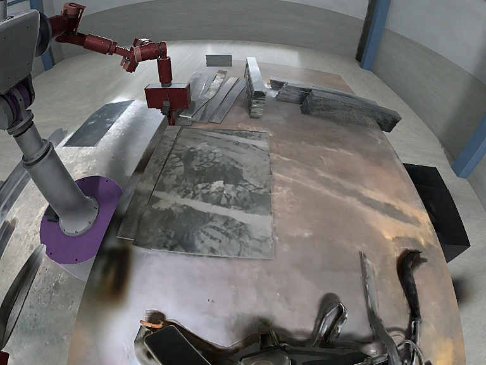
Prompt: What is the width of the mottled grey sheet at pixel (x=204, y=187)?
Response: The real-world width of the mottled grey sheet at pixel (x=204, y=187) is close to 281 mm.

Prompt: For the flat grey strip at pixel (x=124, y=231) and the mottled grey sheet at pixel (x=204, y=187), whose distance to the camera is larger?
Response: Between the flat grey strip at pixel (x=124, y=231) and the mottled grey sheet at pixel (x=204, y=187), the more distant from the lens is the mottled grey sheet.

